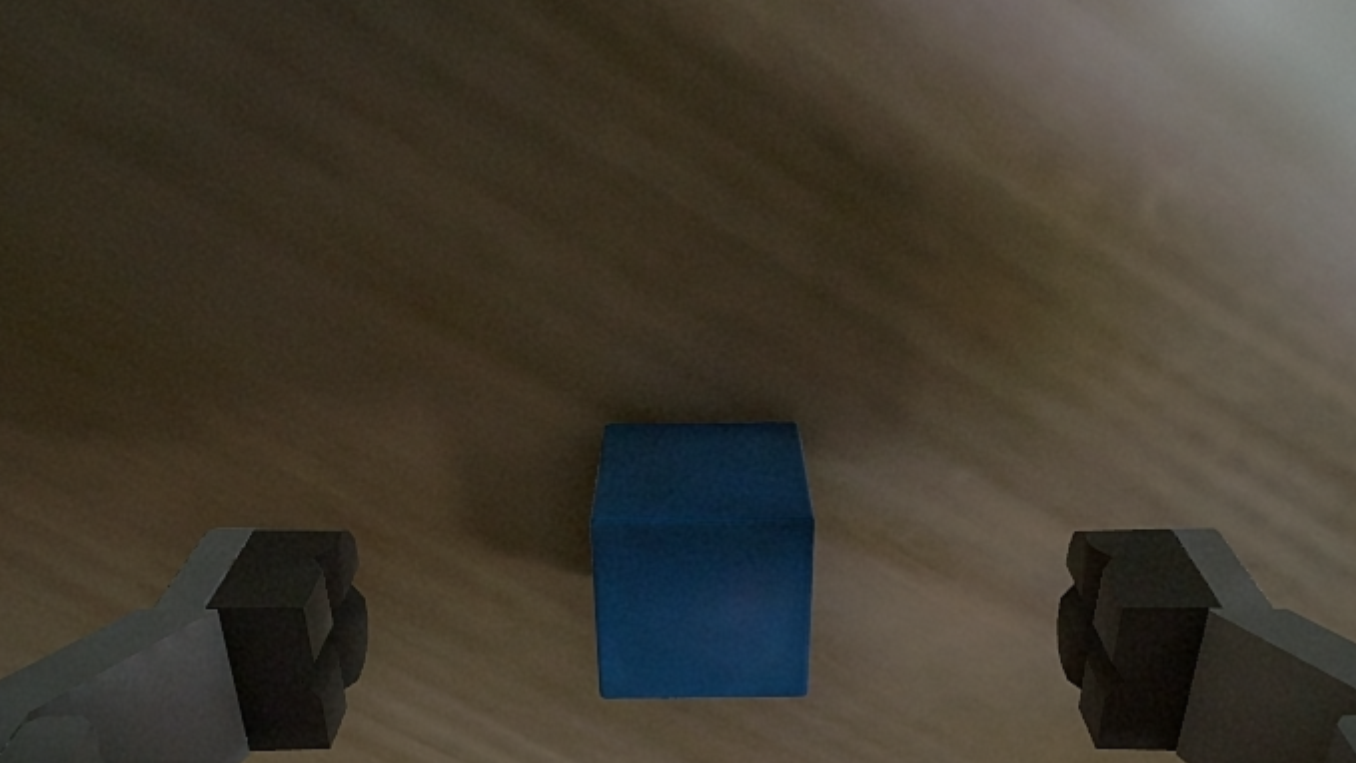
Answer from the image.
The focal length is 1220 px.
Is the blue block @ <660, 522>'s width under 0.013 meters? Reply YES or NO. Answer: NO
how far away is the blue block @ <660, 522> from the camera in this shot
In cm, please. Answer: 13.8
